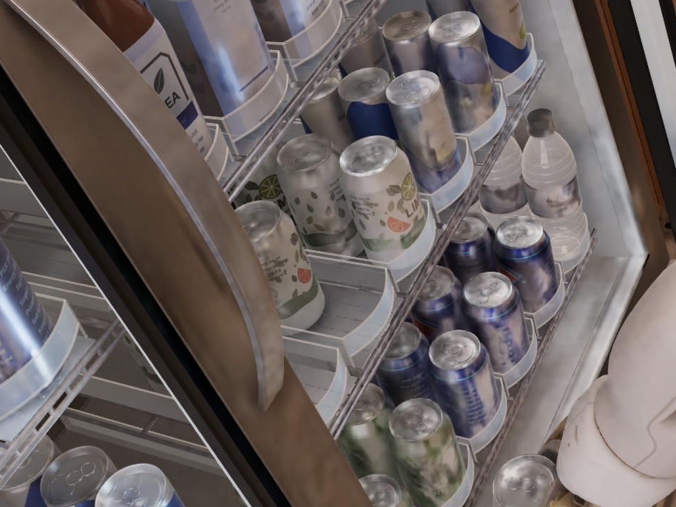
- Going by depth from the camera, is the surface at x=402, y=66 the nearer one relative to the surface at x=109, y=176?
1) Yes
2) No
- 2) No
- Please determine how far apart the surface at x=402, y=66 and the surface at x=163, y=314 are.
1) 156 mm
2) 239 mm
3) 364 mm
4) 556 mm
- 4) 556 mm
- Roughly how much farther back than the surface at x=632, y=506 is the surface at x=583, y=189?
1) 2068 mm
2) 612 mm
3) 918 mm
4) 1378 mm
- 2) 612 mm
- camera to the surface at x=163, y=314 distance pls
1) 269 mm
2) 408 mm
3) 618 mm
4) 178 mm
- 3) 618 mm
